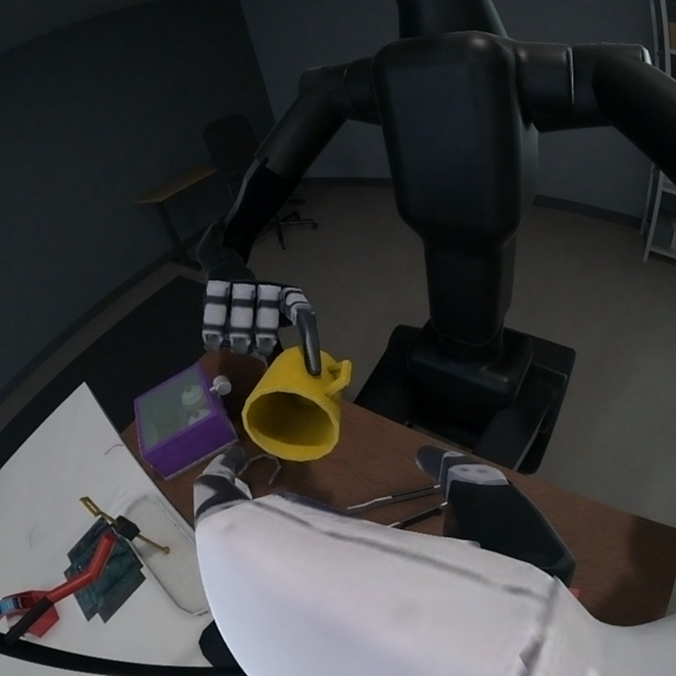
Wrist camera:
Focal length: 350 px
From the lens, the cake box at (175, 434) is about 43 centimeters away.
In the comparison between the yellow cup at (295, 407) and the point at (113, 575), the closer to the camera is the yellow cup at (295, 407).
The distance between the lens and the point at (312, 426) is 25 centimeters.
The straight-line distance between the yellow cup at (295, 407) and the cake box at (175, 434) is 26 centimeters.
The long platter at (151, 524) has a depth from the camera of 40 centimeters.
The estimated depth of the point at (434, 435) from the camera is 123 centimeters.
From the camera's viewpoint, the closer of the point at (504, 52) and the point at (576, 452) is the point at (504, 52).
